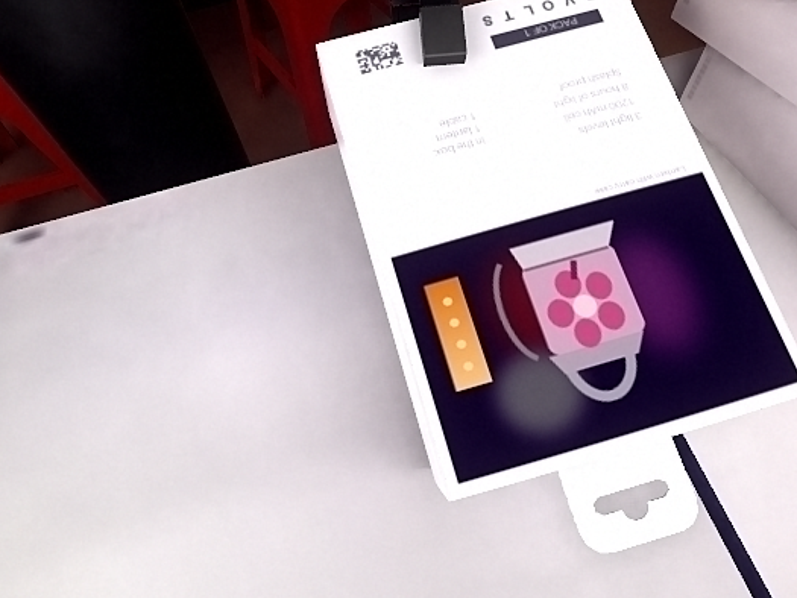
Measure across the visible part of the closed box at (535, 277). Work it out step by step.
True span ≈ 11.9 cm
Endpoints: (388, 320), (736, 220)
Apparent span = sqrt((736 - 388)^2 + (320 - 220)^2) = 362 px
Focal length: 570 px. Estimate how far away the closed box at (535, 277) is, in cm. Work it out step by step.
Depth = focal length * true span / apparent span = 570 * 11.9 / 362 = 18.7 cm
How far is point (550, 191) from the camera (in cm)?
19.2
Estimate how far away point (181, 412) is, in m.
0.251
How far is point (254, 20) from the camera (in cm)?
131.5
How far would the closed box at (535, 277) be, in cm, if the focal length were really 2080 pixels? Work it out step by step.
Depth = focal length * true span / apparent span = 2080 * 11.9 / 362 = 68.4 cm
